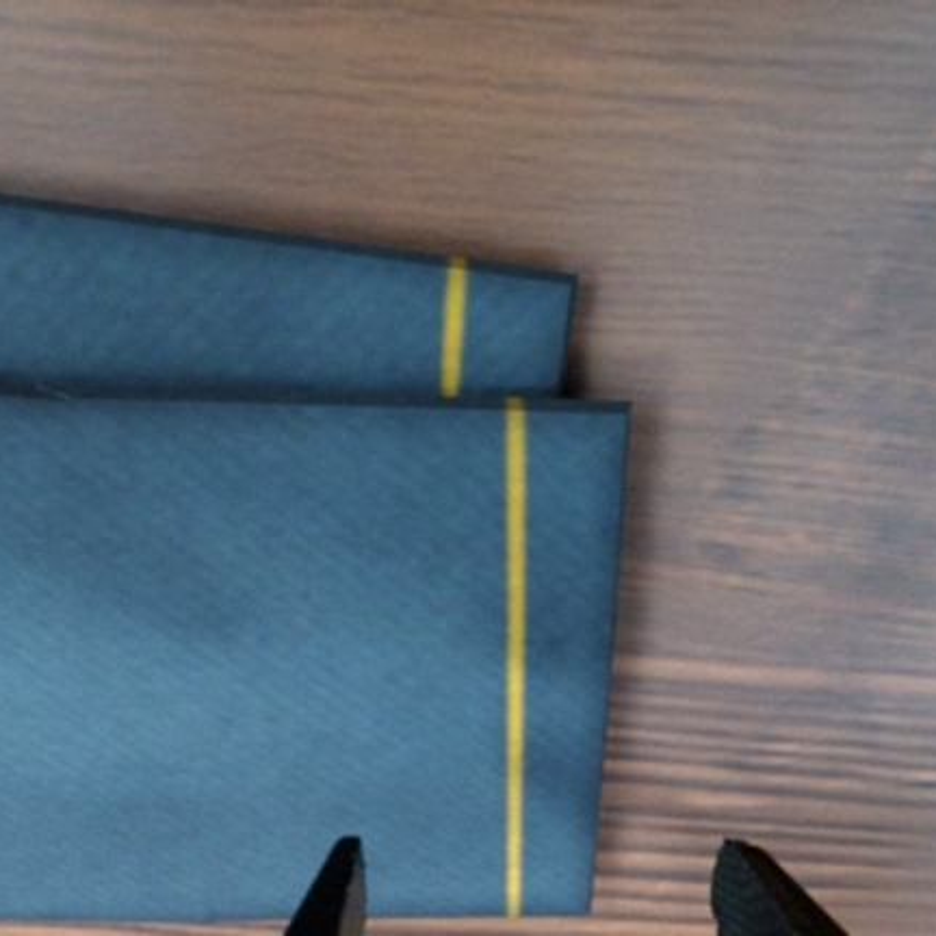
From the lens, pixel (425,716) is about 0.116 m away.
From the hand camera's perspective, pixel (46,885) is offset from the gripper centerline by 0.044 m down.
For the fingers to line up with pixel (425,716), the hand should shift 0.018 m left.
